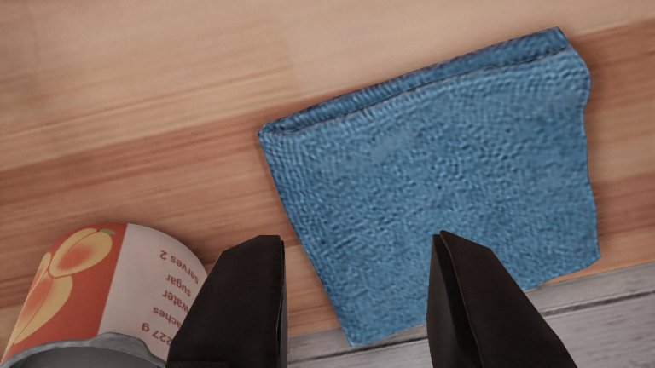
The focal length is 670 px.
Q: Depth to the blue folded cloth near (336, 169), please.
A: 8.7 inches.
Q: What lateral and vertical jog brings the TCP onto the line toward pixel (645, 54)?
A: 3.8 inches to the right / 0.6 inches up.
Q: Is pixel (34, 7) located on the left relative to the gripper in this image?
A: Yes.
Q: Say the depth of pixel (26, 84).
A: 8.2 inches.
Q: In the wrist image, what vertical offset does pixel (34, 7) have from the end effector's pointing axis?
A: 1.3 inches up.
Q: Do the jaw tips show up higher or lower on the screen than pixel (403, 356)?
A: Higher.
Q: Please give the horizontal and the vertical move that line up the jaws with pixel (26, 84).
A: 3.9 inches to the left / 0.3 inches up.
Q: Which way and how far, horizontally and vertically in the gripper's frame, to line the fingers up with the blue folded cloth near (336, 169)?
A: 0.1 inches to the left / 0.8 inches down.
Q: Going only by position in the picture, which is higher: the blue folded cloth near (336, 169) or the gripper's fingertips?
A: The blue folded cloth near (336, 169).
